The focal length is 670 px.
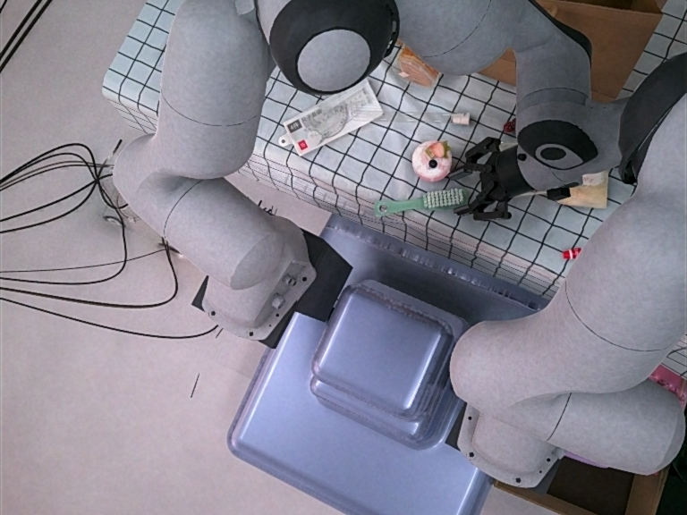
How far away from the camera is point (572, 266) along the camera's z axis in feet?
1.935

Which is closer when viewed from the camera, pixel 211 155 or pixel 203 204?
pixel 211 155

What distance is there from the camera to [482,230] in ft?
3.754

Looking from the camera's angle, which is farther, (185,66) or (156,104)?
(156,104)

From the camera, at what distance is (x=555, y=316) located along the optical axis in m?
0.617

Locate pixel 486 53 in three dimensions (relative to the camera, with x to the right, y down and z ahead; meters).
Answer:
(0.149, -0.214, 0.696)

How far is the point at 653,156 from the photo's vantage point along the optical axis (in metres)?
0.533

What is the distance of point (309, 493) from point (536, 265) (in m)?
0.730

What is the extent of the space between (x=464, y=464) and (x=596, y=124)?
825 millimetres

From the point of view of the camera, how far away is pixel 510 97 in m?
1.176

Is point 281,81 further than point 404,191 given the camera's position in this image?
Yes

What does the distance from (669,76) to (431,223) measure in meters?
0.655

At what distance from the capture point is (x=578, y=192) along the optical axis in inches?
43.10

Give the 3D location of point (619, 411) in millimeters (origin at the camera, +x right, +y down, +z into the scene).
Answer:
(283, 158, 684)

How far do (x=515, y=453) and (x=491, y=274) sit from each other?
16.22 inches

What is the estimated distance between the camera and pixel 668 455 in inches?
26.93

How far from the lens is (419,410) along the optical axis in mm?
1109
